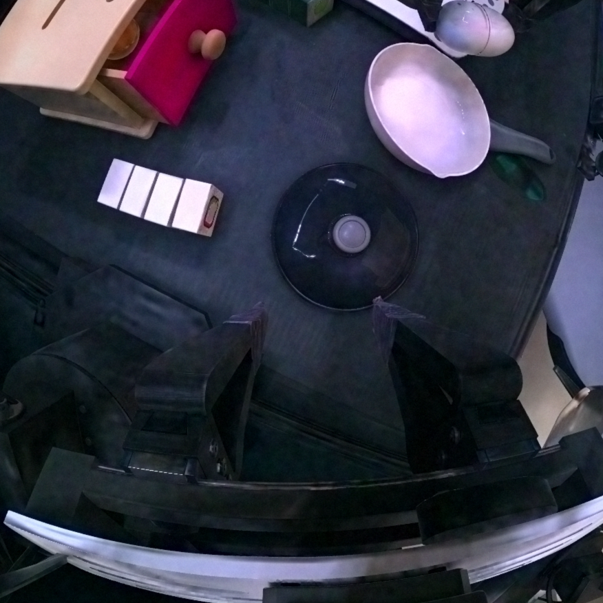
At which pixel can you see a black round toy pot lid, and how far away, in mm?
(337, 219), 238 mm

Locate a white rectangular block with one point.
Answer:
[168, 195]

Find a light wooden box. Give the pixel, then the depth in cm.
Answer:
(49, 29), 12.7 cm

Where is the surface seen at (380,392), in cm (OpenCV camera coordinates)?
(6.8, 7.8, 27.4)

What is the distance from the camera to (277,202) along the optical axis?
253 mm

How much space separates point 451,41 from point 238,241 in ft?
0.693

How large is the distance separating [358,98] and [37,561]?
1.078ft

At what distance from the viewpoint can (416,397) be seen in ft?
0.372

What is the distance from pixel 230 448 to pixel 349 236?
0.164m

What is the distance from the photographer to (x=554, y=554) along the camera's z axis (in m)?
0.219

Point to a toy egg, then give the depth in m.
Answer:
(493, 36), 0.132 m

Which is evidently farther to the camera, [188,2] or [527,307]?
[527,307]

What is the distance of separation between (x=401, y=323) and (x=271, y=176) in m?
0.181

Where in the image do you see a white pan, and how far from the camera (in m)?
(403, 99), 0.229 m

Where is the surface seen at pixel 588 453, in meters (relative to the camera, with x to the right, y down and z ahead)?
(0.075, 0.040, 0.058)

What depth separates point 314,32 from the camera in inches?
9.14

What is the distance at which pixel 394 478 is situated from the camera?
0.213 ft

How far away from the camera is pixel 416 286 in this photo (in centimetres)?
26.2

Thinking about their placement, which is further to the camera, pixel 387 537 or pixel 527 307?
pixel 527 307

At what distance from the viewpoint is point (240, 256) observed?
0.258 metres

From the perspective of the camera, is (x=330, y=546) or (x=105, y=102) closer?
(x=330, y=546)

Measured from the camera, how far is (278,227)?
9.73 inches
